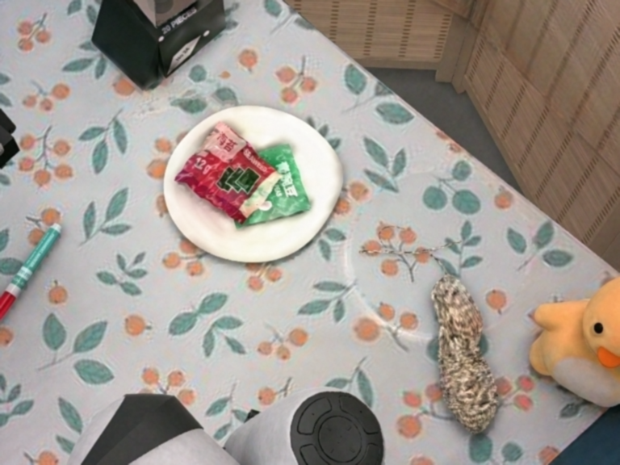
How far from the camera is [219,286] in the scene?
1460 millimetres

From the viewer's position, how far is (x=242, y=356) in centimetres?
142.9

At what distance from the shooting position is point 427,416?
4.621 ft

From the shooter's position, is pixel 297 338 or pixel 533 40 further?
pixel 533 40

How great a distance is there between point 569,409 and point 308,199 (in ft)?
1.31

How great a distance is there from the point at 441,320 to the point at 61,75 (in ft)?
1.88

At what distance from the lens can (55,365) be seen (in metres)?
1.42

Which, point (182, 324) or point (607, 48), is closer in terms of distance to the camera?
point (182, 324)

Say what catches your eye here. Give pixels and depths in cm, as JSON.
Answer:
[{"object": "red snack packet", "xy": [232, 180], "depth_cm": 148.2}, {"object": "black box", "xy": [187, 33], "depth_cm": 152.5}, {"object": "white plate", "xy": [282, 241], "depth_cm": 147.2}, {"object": "green snack packet", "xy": [278, 157], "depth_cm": 151.6}]

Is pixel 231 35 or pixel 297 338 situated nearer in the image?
pixel 297 338

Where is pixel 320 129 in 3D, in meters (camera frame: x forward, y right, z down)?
(1.539, 0.014, -0.130)

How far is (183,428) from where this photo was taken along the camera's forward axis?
0.82 metres

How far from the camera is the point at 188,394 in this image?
4.628ft

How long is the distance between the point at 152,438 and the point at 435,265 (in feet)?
2.38

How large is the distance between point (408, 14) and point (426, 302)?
898 millimetres

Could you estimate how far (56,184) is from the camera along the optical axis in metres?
1.50

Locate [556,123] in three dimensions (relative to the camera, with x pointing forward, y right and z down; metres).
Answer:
(2.046, 0.413, -0.182)

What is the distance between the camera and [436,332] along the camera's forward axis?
1.45m
